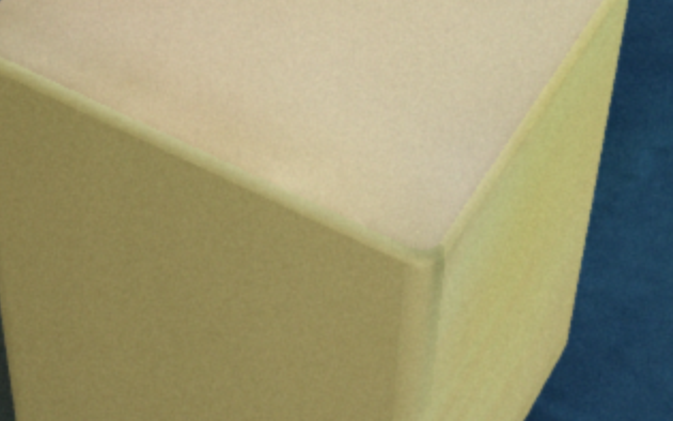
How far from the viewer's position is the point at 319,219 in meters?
0.22

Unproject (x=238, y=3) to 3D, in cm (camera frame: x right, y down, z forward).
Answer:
(-1.3, -2.7, 24.6)

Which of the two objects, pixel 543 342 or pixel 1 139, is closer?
pixel 1 139

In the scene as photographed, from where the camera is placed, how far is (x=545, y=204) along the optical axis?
0.26 metres

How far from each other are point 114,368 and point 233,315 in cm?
3.1

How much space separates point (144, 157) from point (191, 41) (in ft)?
0.06

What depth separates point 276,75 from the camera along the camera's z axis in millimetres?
236

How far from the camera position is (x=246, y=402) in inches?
10.07

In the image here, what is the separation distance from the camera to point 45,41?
23.9 centimetres

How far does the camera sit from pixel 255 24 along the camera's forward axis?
0.24 m

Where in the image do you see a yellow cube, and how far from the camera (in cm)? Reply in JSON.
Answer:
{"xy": [300, 349], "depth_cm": 24.1}

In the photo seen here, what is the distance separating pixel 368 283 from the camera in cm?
22.5

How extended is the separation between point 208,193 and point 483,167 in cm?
3.4

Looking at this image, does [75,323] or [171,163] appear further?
[75,323]

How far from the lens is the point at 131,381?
26.8 cm

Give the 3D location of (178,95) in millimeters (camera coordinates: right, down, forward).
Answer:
(-19, -14, 233)

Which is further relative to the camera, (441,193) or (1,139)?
(1,139)
